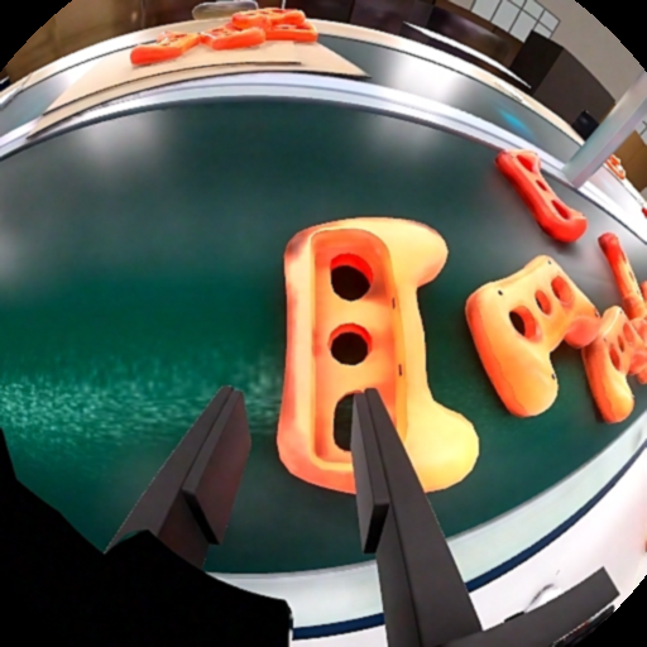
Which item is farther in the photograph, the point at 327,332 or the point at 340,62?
the point at 340,62

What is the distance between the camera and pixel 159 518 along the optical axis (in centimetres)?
3.5

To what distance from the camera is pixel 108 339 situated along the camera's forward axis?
0.413ft

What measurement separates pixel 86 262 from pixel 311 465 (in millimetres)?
185

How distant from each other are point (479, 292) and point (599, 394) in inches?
6.74

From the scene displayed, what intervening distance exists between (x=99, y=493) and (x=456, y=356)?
220 mm

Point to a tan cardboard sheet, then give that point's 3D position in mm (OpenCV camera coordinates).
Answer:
(278, 48), at (-73, -449, 301)

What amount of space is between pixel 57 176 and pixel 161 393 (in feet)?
0.836

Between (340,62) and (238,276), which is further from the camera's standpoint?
(340,62)

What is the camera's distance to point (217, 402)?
0.238 feet

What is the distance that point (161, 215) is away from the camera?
0.525ft

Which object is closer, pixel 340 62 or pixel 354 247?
pixel 354 247

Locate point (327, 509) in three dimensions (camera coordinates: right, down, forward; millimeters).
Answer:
(2, 91, 117)

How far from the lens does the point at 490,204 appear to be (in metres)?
0.230

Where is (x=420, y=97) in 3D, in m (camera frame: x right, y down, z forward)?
(0.137, -0.321, 0.295)

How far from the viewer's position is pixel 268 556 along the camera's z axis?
103 mm

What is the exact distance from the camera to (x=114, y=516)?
93 millimetres

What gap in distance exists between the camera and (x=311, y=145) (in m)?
0.210
